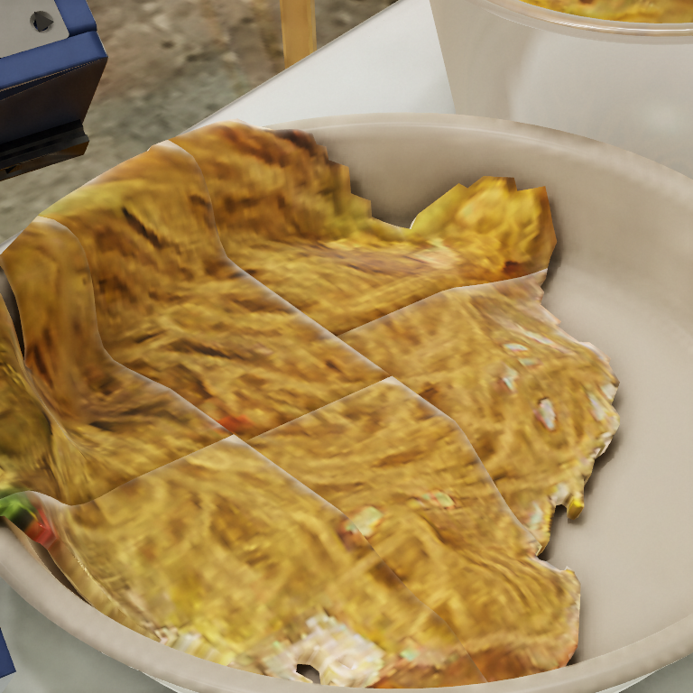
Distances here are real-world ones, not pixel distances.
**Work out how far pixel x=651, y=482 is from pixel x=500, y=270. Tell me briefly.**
About 0.071 metres apart.

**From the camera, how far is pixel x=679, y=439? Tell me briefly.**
0.516 metres, roughly.

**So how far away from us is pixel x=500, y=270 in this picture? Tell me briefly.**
About 0.550 metres from the camera.

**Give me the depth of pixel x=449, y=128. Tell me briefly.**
Close to 0.563 metres.

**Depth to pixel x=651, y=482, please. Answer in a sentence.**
The depth is 0.506 metres.

